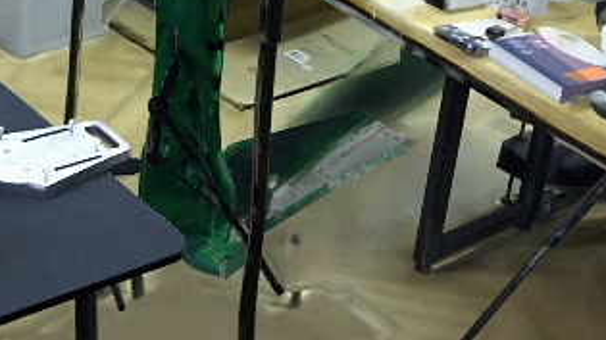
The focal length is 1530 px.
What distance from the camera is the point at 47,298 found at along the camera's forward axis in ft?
7.802

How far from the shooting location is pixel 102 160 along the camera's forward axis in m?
2.704

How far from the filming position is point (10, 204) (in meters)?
2.587

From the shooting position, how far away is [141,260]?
98.35 inches

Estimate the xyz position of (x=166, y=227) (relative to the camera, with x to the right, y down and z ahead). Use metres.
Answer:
(-0.233, 0.098, 2.588)

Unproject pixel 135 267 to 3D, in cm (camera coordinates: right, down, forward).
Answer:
(-27.3, 16.0, 247.8)

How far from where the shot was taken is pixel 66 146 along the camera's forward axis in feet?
8.943

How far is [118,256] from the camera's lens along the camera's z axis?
2.499 metres

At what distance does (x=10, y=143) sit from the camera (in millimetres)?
2713

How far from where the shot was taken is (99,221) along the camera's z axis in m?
2.577

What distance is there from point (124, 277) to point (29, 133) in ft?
1.388

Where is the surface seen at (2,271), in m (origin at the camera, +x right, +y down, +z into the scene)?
(-0.480, 0.163, 2.423)

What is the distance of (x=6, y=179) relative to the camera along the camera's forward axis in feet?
8.562

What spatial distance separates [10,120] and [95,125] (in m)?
0.164
